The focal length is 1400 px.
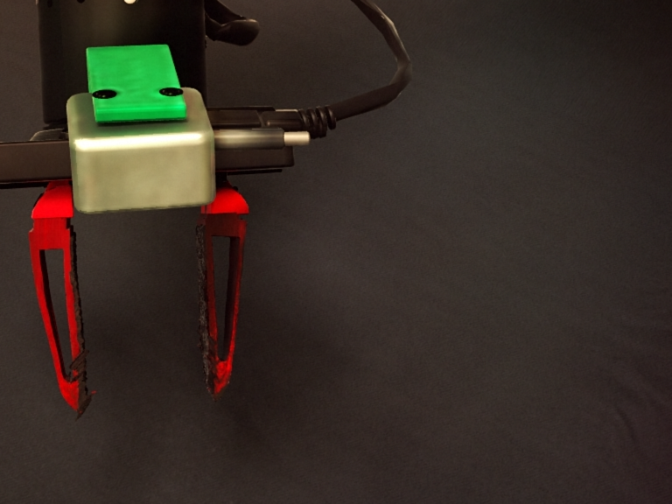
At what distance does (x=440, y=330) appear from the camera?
61.9cm

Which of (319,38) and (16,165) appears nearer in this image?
(16,165)

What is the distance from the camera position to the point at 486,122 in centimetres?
71.0

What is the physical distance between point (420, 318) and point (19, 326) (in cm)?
17.5

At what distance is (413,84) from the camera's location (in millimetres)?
724

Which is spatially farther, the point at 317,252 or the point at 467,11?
the point at 467,11

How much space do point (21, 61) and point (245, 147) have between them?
1.076 feet

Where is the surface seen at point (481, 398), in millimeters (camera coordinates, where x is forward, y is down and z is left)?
(597, 63, -62)

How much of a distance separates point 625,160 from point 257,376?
23.1 centimetres

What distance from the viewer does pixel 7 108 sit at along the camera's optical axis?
2.244ft

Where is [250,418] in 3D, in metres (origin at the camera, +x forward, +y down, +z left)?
(0.579, 0.069, 0.035)

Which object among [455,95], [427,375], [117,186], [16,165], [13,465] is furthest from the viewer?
[455,95]

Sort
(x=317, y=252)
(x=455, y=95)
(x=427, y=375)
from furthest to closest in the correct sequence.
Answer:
(x=455, y=95)
(x=317, y=252)
(x=427, y=375)

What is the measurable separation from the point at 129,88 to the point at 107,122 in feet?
0.06

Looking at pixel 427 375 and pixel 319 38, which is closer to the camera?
pixel 427 375

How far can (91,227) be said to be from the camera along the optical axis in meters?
0.64

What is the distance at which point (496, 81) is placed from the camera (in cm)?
73.1

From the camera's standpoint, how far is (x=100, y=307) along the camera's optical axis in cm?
60.9

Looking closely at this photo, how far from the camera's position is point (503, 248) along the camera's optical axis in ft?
2.15

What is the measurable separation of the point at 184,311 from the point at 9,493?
0.11m

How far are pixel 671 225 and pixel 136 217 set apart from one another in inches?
10.06

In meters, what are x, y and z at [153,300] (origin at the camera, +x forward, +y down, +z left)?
(0.614, 0.021, 0.080)

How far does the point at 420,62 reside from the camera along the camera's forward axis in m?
0.74
